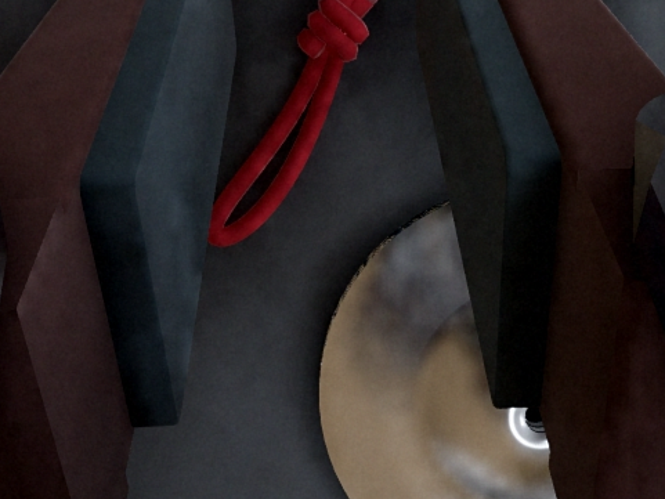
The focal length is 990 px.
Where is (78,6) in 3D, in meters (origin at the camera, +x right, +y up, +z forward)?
(-0.019, 0.018, 0.073)

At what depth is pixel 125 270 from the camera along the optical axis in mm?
58

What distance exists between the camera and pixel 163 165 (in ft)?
0.210

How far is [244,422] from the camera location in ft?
0.434

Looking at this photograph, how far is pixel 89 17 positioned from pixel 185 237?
0.057 ft

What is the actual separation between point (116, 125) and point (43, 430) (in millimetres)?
20

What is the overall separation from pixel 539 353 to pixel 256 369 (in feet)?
0.240

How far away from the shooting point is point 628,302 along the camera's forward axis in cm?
4.4

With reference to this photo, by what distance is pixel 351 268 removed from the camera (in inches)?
5.07

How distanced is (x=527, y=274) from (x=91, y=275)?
0.025 meters

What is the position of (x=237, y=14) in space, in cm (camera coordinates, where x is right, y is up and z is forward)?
(-1.2, 2.9, 12.3)

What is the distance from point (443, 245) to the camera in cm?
12.2

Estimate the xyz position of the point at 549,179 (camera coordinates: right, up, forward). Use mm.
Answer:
(12, 4, 55)

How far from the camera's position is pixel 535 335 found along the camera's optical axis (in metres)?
0.061

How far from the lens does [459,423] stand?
0.396 ft

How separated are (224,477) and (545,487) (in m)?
0.042

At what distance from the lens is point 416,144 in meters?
0.126
